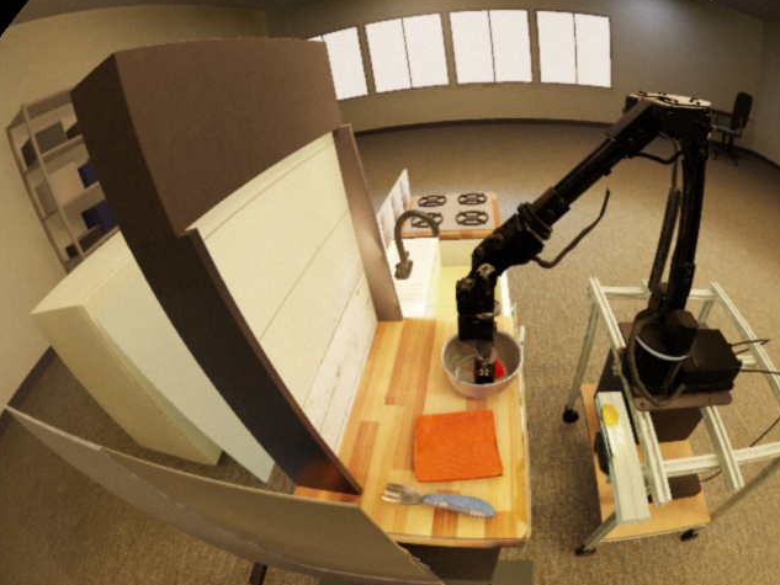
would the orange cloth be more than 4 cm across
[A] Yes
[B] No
A
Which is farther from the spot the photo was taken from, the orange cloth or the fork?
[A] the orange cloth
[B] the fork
A
